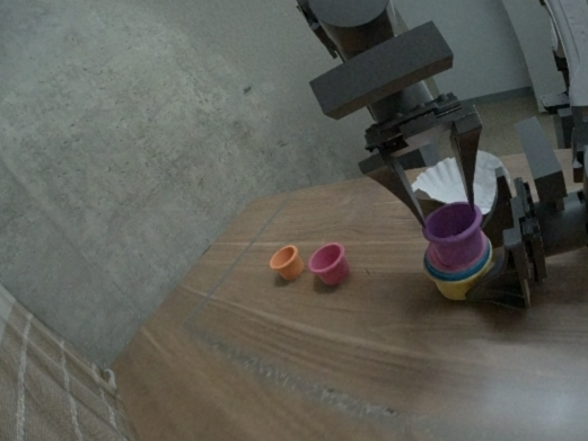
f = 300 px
more distant of the orange cup located at x=280, y=261 / the pink cup located at x=332, y=271: The orange cup.
measured distance the purple cup located at x=463, y=247 to the pink cup located at x=332, y=271: 21.8 cm.
distance camera to the spot at x=17, y=404: 21.2 cm.
farther from camera (the spot at x=279, y=10 vs the purple cup located at x=463, y=247): The spot at x=279, y=10.
the spot at x=287, y=179 rearward offset from the spot at x=520, y=382: 97.9 cm.
